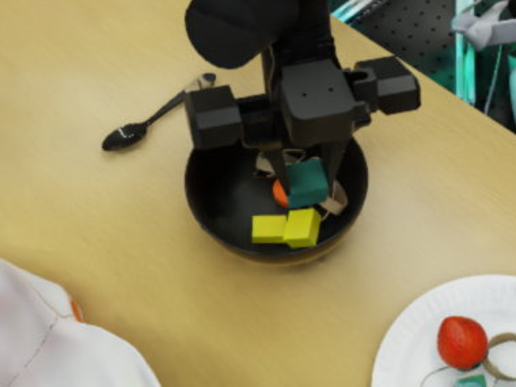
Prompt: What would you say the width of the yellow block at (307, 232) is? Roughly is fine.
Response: approximately 3cm

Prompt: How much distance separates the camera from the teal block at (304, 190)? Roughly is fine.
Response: approximately 69cm

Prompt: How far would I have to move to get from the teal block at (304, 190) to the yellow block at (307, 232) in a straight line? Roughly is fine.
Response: approximately 8cm

